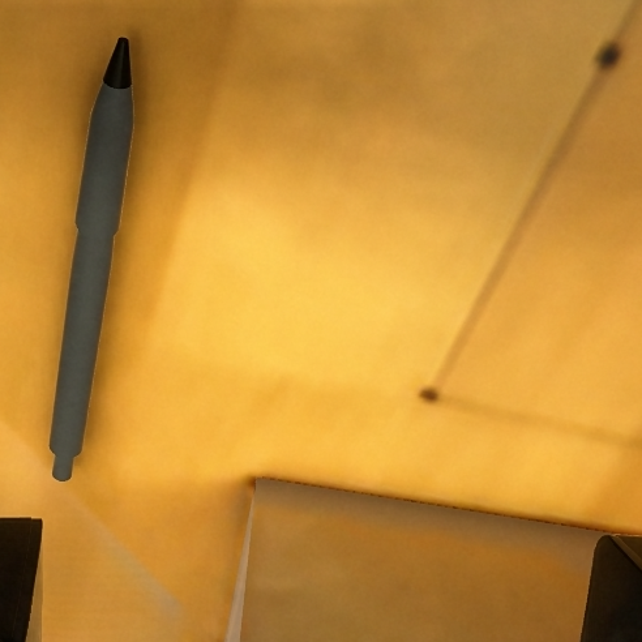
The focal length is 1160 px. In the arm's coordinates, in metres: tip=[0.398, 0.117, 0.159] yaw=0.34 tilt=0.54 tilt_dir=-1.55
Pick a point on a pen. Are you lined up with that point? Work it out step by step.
Pen: at (86, 319)
Spot straight below the gripper: (334, 130)
Error right in the picture ≈ -0.056 m
Error up in the picture ≈ -0.056 m
Picture right, in the arm's axes = (cos(yaw), sin(yaw)) = (cos(0.34), sin(0.34)) = (0.943, 0.333)
Picture up, in the arm's axes = (-sin(yaw), cos(yaw)) = (-0.333, 0.943)
Move = error right × picture right + error up × picture up = -0.056 × (0.943, 0.333) + (-0.056) × (-0.333, 0.943) = (-0.034, -0.071) m
New position = tip + move = (0.398, 0.117) + (-0.034, -0.071) = (0.364, 0.046) m
Length of the move = √((-0.034)² + (-0.071)²) = 0.079 m
Lined up (within 0.02 m)? 0.079 ≥ 0.02, so no
